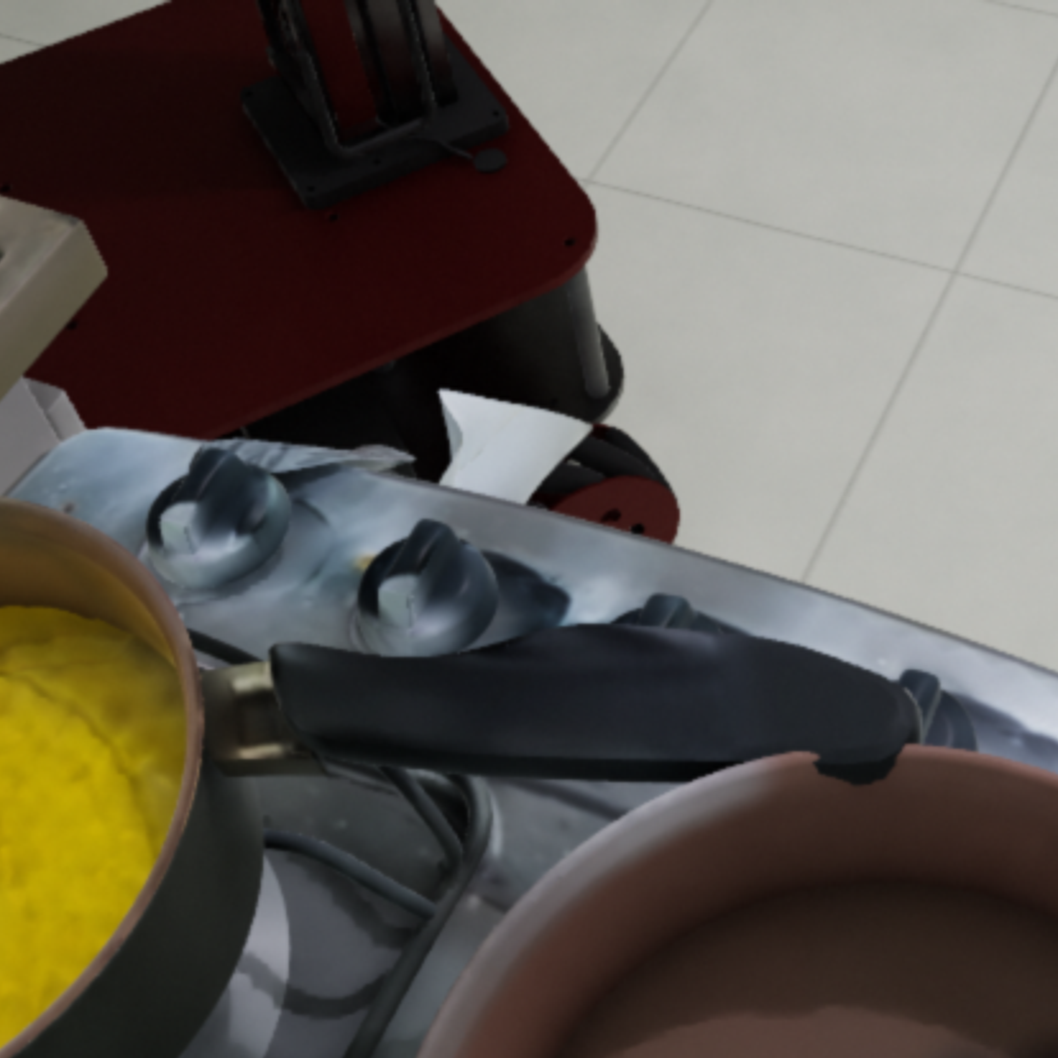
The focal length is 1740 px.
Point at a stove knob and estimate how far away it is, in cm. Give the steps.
Position in the image: (440, 581)
Opposite edges: (368, 644), (480, 554)
Apparent size = √((480 − 368)² + (644 − 554)²) = 144 px
Physical size ≈ 4.5 cm
Depth = focal length × physical size ÷ apparent size = 1740 × 4.5 ÷ 144 = 54.4 cm
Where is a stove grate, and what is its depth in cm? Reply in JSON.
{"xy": [405, 969], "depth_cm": 48.6}
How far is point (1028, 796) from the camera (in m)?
0.385
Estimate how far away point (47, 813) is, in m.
0.453
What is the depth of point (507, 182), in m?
1.474
